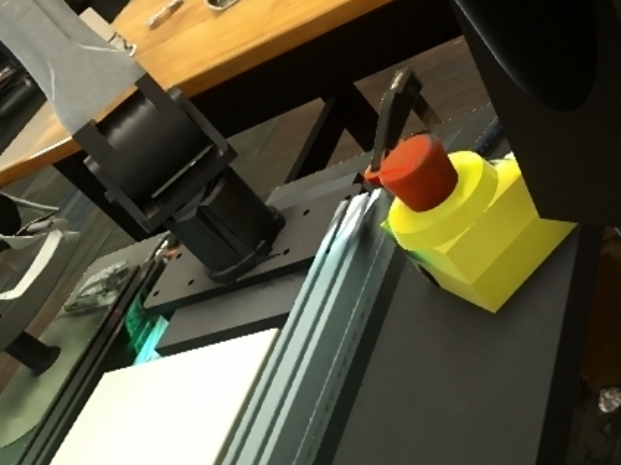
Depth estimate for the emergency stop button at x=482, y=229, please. 22.9 inches
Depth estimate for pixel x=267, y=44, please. 39.2 inches
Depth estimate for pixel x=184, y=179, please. 30.2 inches
